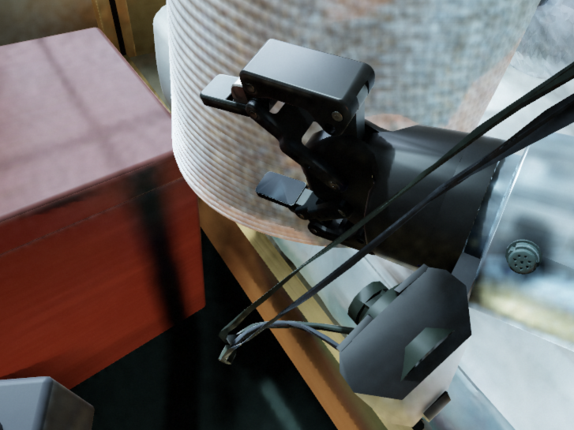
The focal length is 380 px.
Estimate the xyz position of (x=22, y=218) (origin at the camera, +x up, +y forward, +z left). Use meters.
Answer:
(-0.004, 0.469, 0.321)

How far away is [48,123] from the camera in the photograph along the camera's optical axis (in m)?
0.553

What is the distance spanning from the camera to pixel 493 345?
0.420m

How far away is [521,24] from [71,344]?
0.862 metres

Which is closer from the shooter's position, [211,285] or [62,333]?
[62,333]

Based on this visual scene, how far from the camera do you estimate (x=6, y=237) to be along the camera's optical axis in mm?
473

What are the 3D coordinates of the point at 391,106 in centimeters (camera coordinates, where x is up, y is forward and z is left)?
(8.6, 30.4, -8.3)

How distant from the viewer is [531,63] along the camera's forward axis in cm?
78.0

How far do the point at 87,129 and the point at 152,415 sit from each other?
683 millimetres

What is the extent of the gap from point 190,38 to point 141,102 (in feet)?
1.002

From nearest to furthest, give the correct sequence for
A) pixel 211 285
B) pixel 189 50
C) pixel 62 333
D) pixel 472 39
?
1. pixel 472 39
2. pixel 189 50
3. pixel 62 333
4. pixel 211 285

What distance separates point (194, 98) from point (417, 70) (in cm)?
21.0

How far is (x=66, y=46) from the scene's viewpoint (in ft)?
2.169

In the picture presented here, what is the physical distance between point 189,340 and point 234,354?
0.795 metres

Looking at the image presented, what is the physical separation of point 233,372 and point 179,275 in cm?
32.0

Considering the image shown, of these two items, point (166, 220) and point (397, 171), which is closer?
point (397, 171)

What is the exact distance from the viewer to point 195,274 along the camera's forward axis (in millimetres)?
876

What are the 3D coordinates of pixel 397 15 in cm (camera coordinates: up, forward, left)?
(13.2, 25.2, -7.3)

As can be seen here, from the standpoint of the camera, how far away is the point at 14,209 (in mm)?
465

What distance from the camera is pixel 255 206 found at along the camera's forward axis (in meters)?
0.424

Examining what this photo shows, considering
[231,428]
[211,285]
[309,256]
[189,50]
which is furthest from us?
[211,285]

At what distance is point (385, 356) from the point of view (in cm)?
11.1

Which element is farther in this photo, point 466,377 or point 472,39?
point 466,377
